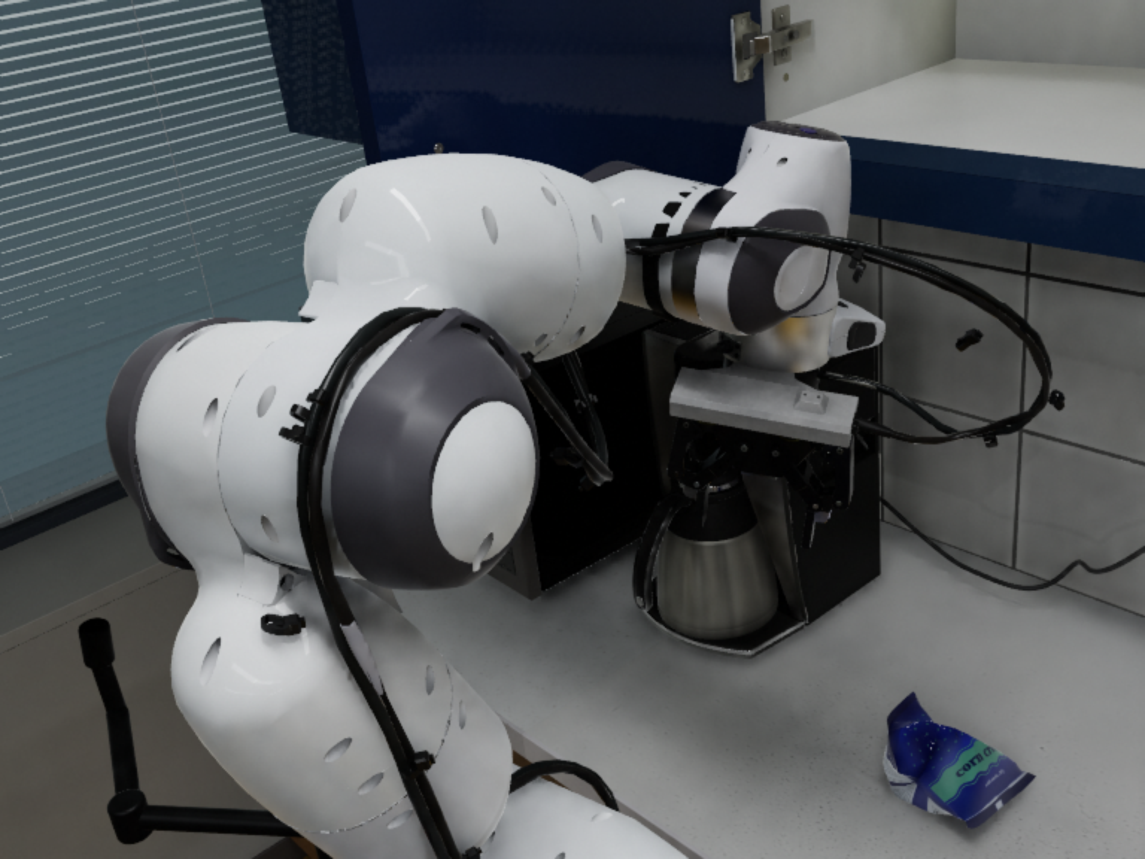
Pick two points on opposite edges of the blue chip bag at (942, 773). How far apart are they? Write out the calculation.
Real span ≈ 8.8 cm
Opposite edges: (919, 808), (969, 735)
Apparent span = √((969 - 919)² + (808 - 735)²) = 88 px
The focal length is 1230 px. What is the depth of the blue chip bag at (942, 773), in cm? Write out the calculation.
Distance = focal length × real span / apparent span = 1230 × 8.8 / 88 = 123.0 cm
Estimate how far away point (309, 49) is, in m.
1.695
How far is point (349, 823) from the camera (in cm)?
56.8
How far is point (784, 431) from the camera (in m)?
0.885
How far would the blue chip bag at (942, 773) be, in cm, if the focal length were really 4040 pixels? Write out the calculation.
Distance = focal length × real span / apparent span = 4040 × 8.8 / 88 = 404.0 cm
